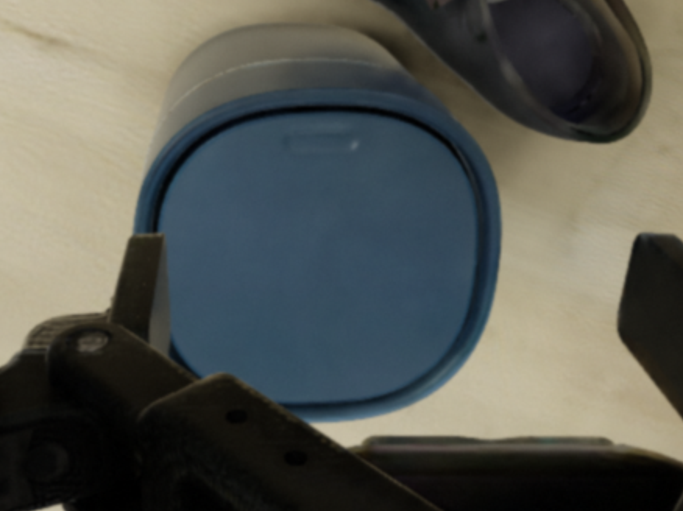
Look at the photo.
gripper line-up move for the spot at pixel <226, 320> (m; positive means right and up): [-0.033, -0.086]
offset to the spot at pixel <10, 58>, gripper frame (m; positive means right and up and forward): [-0.139, -0.017, 0.258]
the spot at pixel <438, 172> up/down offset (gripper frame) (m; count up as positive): -0.028
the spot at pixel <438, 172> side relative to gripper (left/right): right
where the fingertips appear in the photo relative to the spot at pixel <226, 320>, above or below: above
